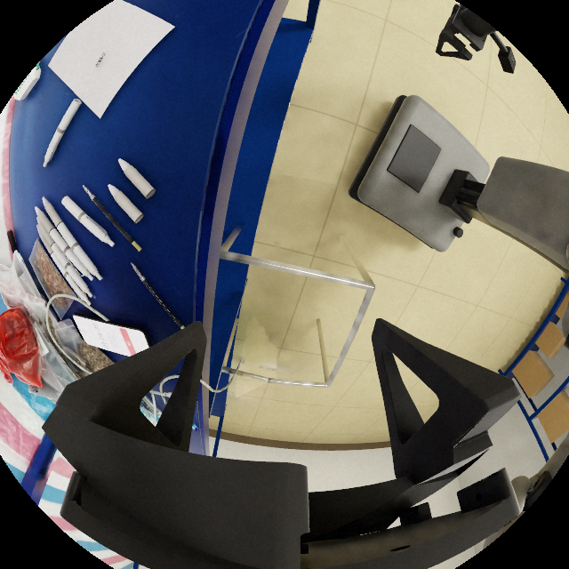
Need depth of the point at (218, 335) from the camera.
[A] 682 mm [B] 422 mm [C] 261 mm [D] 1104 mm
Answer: D
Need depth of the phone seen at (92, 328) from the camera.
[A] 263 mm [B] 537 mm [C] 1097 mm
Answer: A
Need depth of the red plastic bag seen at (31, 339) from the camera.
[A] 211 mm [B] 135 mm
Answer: A
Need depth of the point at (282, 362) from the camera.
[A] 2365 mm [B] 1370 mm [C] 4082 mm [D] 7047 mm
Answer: B
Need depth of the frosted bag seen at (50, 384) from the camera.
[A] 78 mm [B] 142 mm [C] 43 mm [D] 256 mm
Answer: D
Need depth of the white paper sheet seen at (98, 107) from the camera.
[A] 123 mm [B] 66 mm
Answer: A
